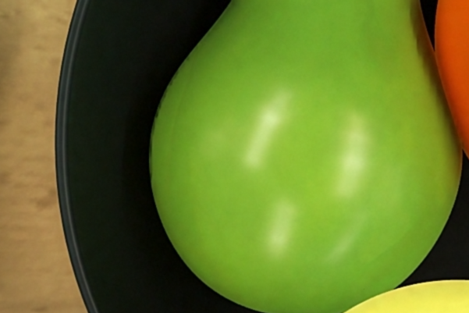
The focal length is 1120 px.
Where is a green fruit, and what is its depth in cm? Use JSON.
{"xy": [275, 154], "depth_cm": 20.5}
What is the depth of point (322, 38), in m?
0.21
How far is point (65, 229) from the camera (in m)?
0.21
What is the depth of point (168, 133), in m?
0.22
